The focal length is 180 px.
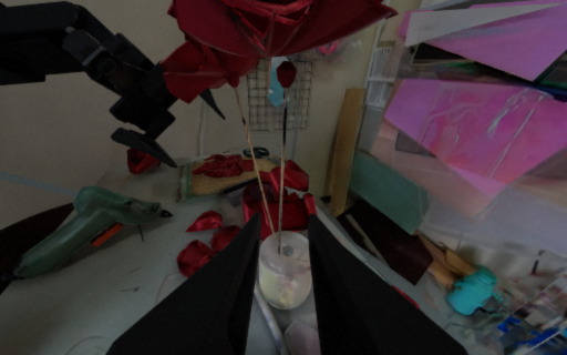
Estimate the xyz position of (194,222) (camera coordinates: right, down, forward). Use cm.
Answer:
(-14.2, 7.1, 29.0)

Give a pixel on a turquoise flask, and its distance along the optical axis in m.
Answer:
(470, 300), 0.806 m

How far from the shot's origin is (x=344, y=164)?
3.967 feet

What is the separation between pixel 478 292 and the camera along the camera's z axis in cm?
77.9

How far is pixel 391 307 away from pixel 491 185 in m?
0.88

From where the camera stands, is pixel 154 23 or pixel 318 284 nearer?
pixel 318 284

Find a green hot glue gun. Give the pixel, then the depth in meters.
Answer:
[121,208], 0.229 meters

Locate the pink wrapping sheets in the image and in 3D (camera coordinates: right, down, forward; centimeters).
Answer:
[498, 139], at (70.0, -12.4, 59.2)

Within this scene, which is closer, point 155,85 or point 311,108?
point 155,85

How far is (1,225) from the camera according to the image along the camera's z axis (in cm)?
85.9

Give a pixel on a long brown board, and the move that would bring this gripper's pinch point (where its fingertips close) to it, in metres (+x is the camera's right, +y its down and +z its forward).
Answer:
[350,105], offset (0.390, -0.442, 0.951)

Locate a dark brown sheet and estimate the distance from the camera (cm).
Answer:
[382,240], 113.3 cm

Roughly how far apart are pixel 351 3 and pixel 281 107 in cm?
102.5

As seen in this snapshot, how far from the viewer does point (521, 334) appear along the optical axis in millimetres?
790

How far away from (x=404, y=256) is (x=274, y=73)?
1.21 m

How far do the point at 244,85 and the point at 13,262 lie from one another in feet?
3.84

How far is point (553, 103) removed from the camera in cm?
49.3

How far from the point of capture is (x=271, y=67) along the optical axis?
0.86 m

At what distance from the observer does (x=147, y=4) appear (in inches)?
27.30

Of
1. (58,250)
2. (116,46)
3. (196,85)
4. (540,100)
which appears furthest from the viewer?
(540,100)

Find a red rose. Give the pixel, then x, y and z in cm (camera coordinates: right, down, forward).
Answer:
(193,66), at (-6.9, -8.5, 13.9)

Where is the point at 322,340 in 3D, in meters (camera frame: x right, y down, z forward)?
(0.017, 0.069, 0.078)

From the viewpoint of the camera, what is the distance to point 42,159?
798 mm
